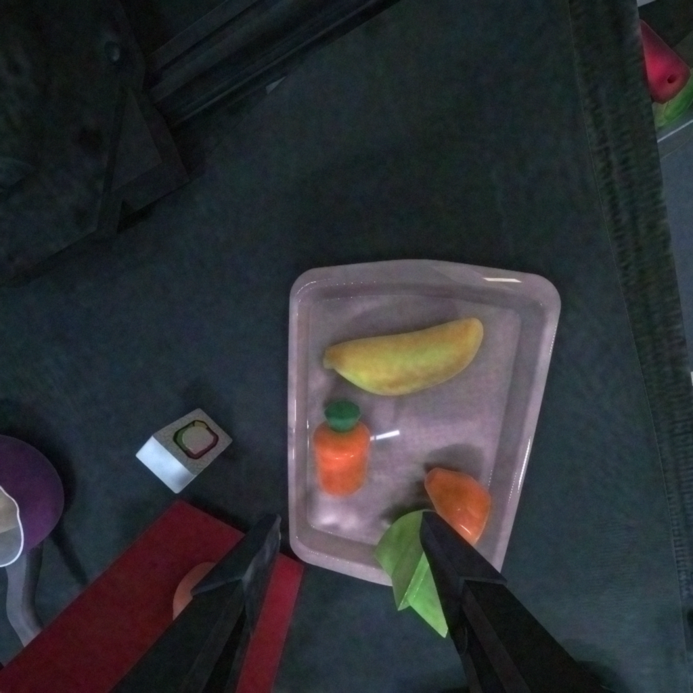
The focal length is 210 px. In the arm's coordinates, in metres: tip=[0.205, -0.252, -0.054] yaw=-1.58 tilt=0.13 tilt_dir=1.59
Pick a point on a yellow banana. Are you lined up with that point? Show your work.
Yellow banana: pixel (352, 361)
Going straight down, the gripper lands at: (355, 471)
Offset right in the image ≈ -0.002 m
Offset up in the image ≈ 0.064 m
Image right, in the arm's axes = (cos(yaw), sin(yaw)) = (cos(-1.58), sin(-1.58)) = (-0.009, -1.000)
Image up, in the arm's axes = (-sin(yaw), cos(yaw)) = (1.000, -0.009)
Move = offset right × image right + offset up × image up = -0.002 × (-0.009, -1.000) + 0.064 × (1.000, -0.009) = (0.064, 0.001) m
Target = tip + move = (0.205, -0.252) + (0.064, 0.001) = (0.269, -0.251) m
Distance to move = √(0.064² + 0.001²) = 0.064 m
Lined up (within 0.02 m)? 0.064 ≥ 0.02, so no
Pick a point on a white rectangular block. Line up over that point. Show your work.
White rectangular block: pixel (182, 453)
Going straight down, the gripper lands at: (355, 471)
Offset right in the image ≈ -0.109 m
Offset up in the image ≈ 0.001 m
Image right, in the arm's axes = (cos(yaw), sin(yaw)) = (cos(-1.58), sin(-1.58)) = (-0.009, -1.000)
Image up, in the arm's axes = (-sin(yaw), cos(yaw)) = (1.000, -0.009)
Move = offset right × image right + offset up × image up = -0.109 × (-0.009, -1.000) + 0.001 × (1.000, -0.009) = (0.002, 0.109) m
Target = tip + move = (0.205, -0.252) + (0.002, 0.109) = (0.207, -0.143) m
Distance to move = √(0.002² + 0.109²) = 0.109 m
Lined up already (within 0.02 m)? 0.109 ≥ 0.02, so no
